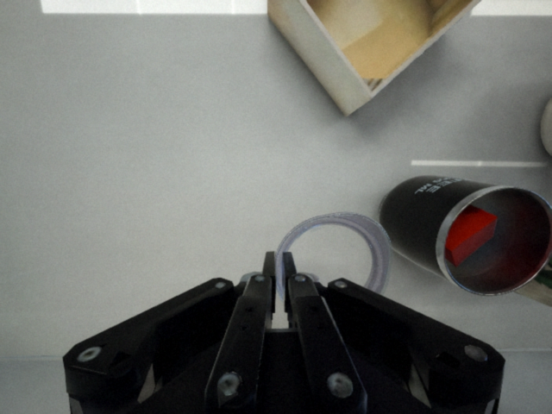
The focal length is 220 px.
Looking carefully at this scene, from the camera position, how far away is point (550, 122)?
23.0 cm

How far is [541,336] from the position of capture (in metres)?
0.299

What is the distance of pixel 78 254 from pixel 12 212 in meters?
0.088

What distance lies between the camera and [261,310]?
0.076m

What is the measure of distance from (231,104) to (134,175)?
14.0 centimetres

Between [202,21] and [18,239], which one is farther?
[18,239]

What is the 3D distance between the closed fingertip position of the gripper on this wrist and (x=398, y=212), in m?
0.127

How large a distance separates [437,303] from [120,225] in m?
0.418

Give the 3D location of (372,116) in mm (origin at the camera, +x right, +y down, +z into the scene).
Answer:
(108, -101, 244)

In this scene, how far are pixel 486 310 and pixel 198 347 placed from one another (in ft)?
1.245

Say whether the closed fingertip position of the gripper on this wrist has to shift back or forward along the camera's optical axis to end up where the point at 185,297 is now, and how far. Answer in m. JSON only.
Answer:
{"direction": "back", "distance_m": 0.062}

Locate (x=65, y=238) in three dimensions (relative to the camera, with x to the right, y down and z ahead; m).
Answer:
(-0.258, 0.039, 0.265)

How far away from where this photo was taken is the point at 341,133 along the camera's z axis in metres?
0.246

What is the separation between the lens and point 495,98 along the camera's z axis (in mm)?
242

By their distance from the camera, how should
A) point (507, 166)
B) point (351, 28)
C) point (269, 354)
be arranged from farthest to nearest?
point (507, 166)
point (351, 28)
point (269, 354)

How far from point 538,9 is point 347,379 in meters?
0.397

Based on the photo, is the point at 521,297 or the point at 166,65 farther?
the point at 521,297

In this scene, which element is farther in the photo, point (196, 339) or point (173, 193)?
point (173, 193)

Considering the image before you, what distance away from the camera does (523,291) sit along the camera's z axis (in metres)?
0.188

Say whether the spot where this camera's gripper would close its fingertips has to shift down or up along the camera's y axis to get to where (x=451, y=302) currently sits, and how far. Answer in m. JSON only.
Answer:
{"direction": "down", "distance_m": 0.084}

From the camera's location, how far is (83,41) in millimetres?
226

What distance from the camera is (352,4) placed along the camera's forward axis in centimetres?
21.9

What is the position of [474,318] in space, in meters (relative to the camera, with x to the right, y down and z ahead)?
(0.269, 0.151, 0.292)

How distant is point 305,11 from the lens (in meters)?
0.169

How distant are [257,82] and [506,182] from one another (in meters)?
0.316

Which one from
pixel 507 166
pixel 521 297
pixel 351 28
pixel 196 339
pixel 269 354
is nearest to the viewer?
pixel 269 354

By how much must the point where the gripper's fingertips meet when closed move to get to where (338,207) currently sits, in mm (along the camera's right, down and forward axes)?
(74, -42, 110)
